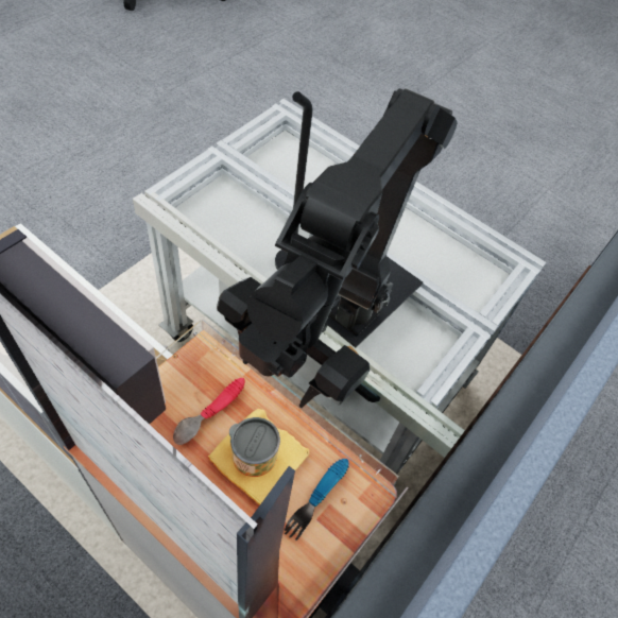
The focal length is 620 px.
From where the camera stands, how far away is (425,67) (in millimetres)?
2378

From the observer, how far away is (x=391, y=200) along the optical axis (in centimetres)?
83.2

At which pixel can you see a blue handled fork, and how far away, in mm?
[333,473], 880 mm

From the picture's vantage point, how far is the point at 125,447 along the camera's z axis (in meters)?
0.60

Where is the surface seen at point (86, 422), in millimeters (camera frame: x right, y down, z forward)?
(-237, 121, 674)

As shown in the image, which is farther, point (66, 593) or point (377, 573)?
point (66, 593)

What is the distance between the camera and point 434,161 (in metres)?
2.08

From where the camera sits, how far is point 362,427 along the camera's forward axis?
1.31 m

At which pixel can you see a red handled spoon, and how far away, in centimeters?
[186, 434], 89.7 centimeters

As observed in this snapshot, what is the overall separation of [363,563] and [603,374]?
2.773 feet

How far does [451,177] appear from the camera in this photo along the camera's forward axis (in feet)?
6.70

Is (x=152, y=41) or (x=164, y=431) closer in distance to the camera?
(x=164, y=431)

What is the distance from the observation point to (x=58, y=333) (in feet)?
1.71

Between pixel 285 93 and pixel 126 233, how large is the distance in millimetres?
815

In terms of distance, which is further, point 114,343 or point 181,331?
point 181,331

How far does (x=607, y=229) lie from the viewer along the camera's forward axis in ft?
6.49

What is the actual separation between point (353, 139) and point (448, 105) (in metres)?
0.43

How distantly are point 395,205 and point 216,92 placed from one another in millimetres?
1533

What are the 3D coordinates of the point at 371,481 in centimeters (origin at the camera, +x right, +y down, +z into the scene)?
(9.0, 25.0, 89.5)
